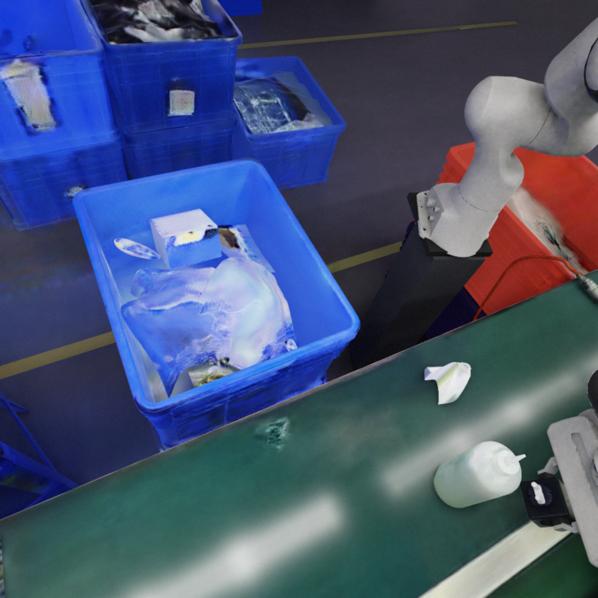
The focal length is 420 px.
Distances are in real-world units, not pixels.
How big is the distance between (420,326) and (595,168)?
0.823 meters

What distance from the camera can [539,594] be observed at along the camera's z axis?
67.0 cm

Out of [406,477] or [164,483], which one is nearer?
[164,483]

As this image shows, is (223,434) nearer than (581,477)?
No

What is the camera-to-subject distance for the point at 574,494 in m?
0.612

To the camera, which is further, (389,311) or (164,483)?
(389,311)

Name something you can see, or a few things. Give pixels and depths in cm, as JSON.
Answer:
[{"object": "small carton", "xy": [188, 236], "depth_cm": 106.7}, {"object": "plastic bag", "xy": [159, 293], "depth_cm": 104.1}, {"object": "white scrap", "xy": [452, 376], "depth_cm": 78.1}, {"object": "white squeeze bottle", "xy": [463, 487], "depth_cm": 65.2}]

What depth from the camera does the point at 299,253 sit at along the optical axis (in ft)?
3.582

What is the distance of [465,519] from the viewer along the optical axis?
2.349ft

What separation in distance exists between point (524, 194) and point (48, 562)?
1.752 m

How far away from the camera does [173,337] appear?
978 mm

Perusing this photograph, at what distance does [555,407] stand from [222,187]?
3.207 feet

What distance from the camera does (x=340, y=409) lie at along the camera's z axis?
2.587 feet

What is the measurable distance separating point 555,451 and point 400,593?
12.66 inches

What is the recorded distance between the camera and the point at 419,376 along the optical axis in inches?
33.50

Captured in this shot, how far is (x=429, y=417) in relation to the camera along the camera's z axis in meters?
0.806

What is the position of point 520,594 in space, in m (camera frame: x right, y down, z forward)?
(0.347, 0.463, 0.665)

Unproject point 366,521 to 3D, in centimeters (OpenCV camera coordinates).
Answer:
(11.0, 36.2, 69.1)
